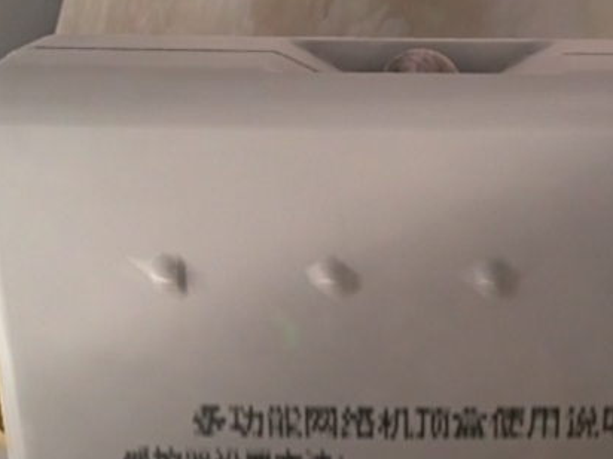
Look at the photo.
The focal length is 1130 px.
In this picture, how far from the camera is the spot at pixel <481, 3>?
Looking through the camera, the spot at pixel <481, 3> is about 35.6 cm away.

Kindly provide the distance between the spot at pixel <289, 455> and the spot at pixel <459, 388>.
The segment joining the spot at pixel <289, 455> and the spot at pixel <459, 388> has a length of 1.0 cm.

How much distance separates the camera from the spot at pixel <604, 386>?
Measured from the camera, the spot at pixel <604, 386> is 6.0 cm away.

What's the depth of the spot at pixel <426, 122> in this frame?
The picture puts the spot at pixel <426, 122> at a depth of 5.7 cm.

